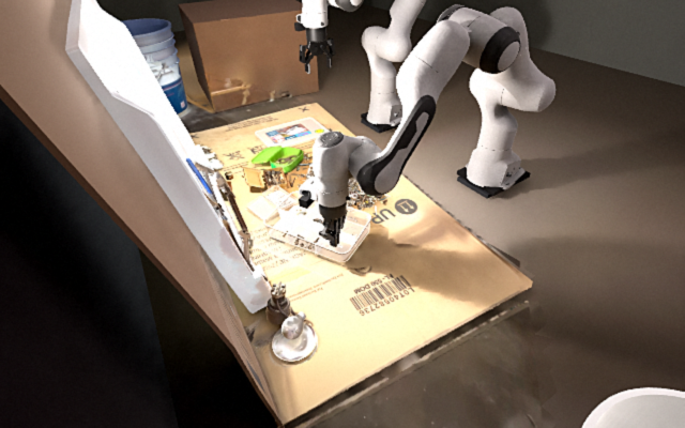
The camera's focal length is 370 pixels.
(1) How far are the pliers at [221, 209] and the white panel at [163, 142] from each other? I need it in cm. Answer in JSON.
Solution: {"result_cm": 57.5}
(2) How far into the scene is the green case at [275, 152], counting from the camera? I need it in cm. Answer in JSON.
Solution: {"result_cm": 147.6}
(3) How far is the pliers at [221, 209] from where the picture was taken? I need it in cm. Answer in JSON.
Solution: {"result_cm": 115.3}
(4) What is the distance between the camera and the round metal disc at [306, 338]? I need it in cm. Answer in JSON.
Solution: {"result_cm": 87.6}
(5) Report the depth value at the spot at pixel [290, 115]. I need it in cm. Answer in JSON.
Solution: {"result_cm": 183.5}
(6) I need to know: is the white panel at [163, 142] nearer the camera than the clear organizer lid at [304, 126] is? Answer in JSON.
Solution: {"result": true}
